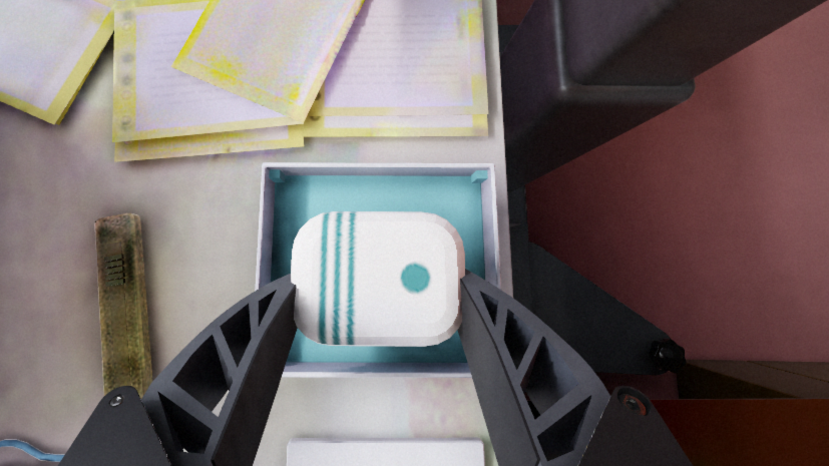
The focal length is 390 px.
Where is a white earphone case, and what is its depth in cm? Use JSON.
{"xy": [356, 267], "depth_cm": 12.6}
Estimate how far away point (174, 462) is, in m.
0.076
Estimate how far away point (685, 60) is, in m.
0.276
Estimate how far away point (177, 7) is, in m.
0.213
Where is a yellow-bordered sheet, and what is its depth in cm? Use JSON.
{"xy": [38, 29], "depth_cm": 21.4}
